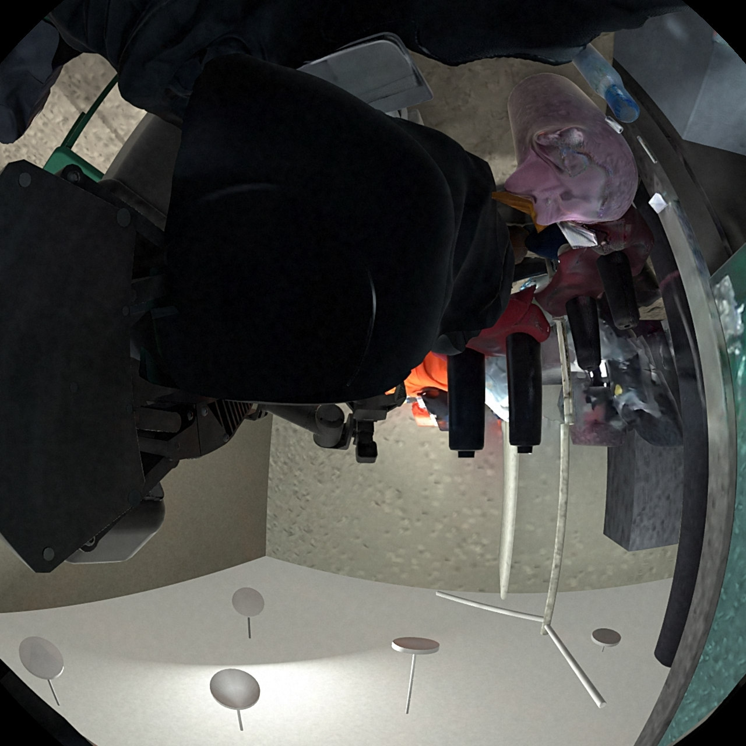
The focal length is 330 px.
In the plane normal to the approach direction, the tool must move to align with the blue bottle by 10.4 in to the right and 8.3 in up.
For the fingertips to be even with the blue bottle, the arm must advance 0.7 in.
